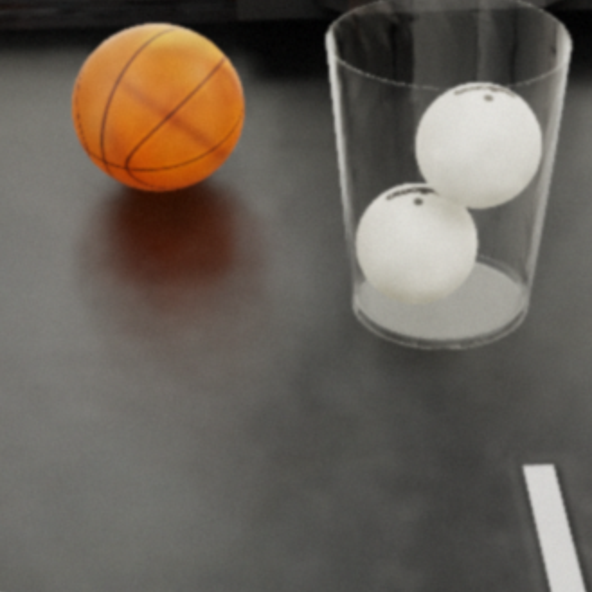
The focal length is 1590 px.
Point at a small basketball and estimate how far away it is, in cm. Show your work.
Location: (155, 94)
Edges: (72, 107), (244, 107)
Size in the image = 244 - 72 = 172 px
Actual size ≈ 6.3 cm
Distance = focal length × actual size / size in the image = 1590 × 6.3 / 172 = 58.2 cm
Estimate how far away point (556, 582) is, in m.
0.415
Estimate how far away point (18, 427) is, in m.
0.481
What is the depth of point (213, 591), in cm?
41.7
